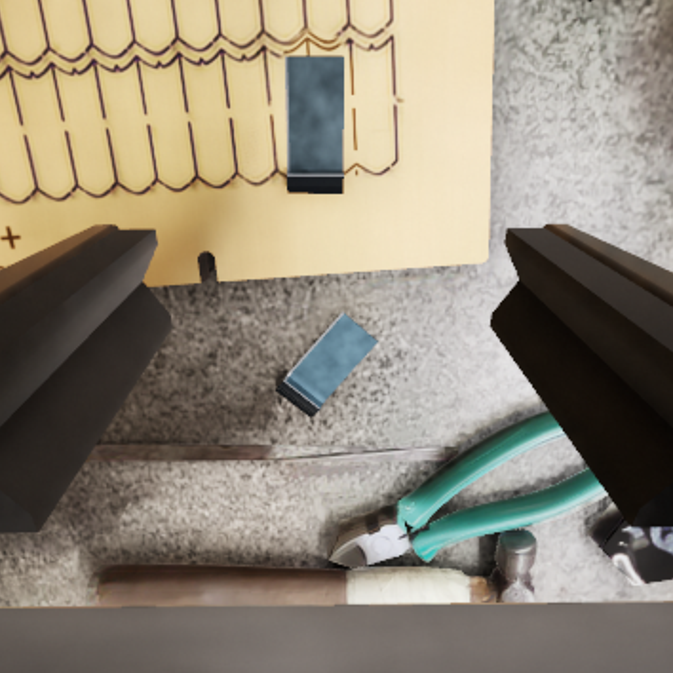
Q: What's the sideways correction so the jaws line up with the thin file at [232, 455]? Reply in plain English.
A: Roughly 2.0 inches left for the thin file at [232, 455].
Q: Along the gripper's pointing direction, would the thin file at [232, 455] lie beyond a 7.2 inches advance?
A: no
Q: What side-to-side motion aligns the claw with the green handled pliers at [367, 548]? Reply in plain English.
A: Just about 0.8 inches right.
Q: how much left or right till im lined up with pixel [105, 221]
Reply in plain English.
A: Best guess: 3.8 inches left.
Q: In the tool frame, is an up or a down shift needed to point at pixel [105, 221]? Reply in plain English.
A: In the gripper's own frame, pointing straight at pixel [105, 221] requires the gripper to move down.
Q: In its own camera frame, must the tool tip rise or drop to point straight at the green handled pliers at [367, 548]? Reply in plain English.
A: It's down.
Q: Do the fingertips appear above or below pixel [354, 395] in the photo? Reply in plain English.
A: The fingertips appear above pixel [354, 395] in the photo.
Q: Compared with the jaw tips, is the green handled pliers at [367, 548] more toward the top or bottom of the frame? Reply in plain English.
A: The green handled pliers at [367, 548] is nearer the bottom of the frame than the jaw tips.
